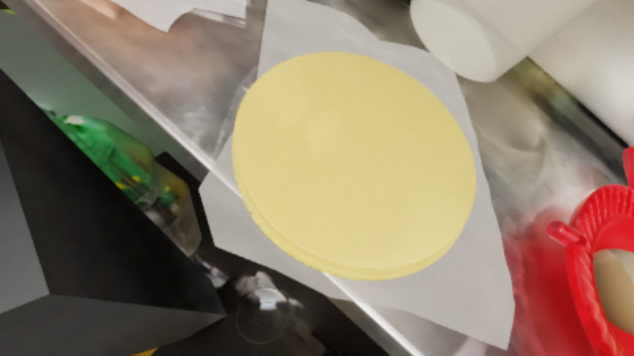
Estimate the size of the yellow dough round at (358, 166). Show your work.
True size ≈ 14.8 cm
Endpoints: (265, 72), (441, 249)
Apparent size = √((441 − 265)² + (249 − 72)²) = 250 px
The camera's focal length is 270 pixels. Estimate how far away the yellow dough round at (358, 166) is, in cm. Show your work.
Distance from the camera = focal length × true size ÷ apparent size = 270 × 14.8 ÷ 250 = 16.0 cm
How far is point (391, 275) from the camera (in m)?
0.142
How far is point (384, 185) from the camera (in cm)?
16.0
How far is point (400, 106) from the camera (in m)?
0.190
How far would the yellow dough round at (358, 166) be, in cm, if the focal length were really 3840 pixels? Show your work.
Distance from the camera = focal length × true size ÷ apparent size = 3840 × 14.8 ÷ 250 = 227.3 cm
